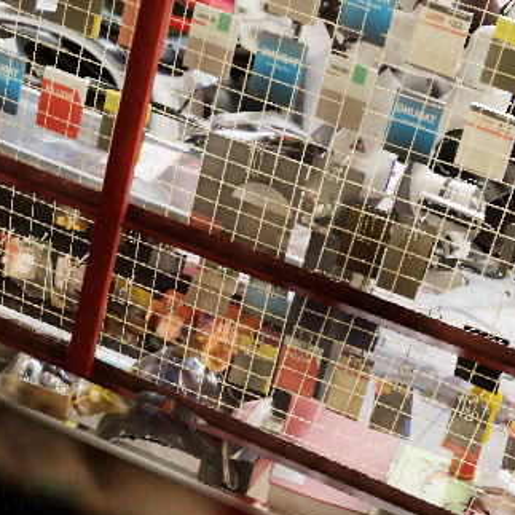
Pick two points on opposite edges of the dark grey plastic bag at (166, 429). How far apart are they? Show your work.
True size: about 25.4 cm
Edge pixels: (118, 411), (234, 455)
Size in pixels = sqrt((234 - 118)^2 + (455 - 411)^2) = 124 px
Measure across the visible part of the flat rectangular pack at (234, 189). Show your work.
True size: about 20.1 cm
Edge pixels: (199, 176), (296, 213)
Size in pixels = sqrt((296 - 199)^2 + (213 - 176)^2) = 104 px
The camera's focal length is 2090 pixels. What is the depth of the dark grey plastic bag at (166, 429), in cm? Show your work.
Depth = focal length * true size / size in pixels = 2090 * 25.4 / 124 = 428.1 cm
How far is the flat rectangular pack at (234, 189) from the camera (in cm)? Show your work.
Depth = focal length * true size / size in pixels = 2090 * 20.1 / 104 = 403.9 cm
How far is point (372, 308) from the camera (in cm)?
390.3
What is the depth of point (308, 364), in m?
4.033
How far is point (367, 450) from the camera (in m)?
4.294
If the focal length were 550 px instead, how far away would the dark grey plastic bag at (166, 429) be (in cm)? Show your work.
Depth = focal length * true size / size in pixels = 550 * 25.4 / 124 = 112.7 cm
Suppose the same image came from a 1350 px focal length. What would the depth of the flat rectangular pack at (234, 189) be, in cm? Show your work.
Depth = focal length * true size / size in pixels = 1350 * 20.1 / 104 = 260.9 cm
